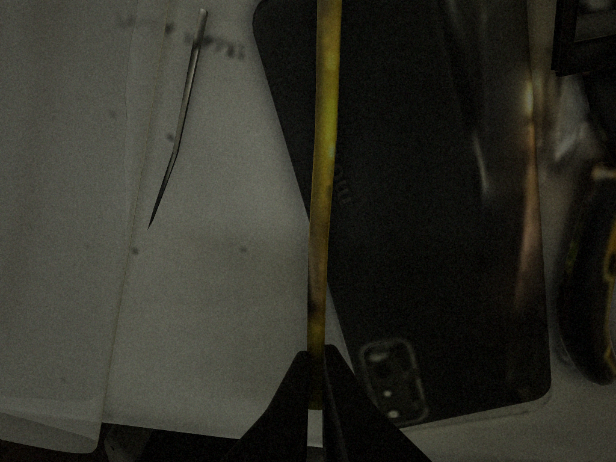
The Euclidean distance from the surface at (x=405, y=252) to the surface at (x=352, y=24) measures 0.073 m.
Out of the surface at (x=520, y=135) and the surface at (x=412, y=396), the one further from the camera is the surface at (x=412, y=396).
From the camera's viewpoint, the closer of the surface at (x=405, y=252) and the surface at (x=275, y=20) is the surface at (x=275, y=20).
The picture puts the surface at (x=463, y=397) at a depth of 0.154 m.
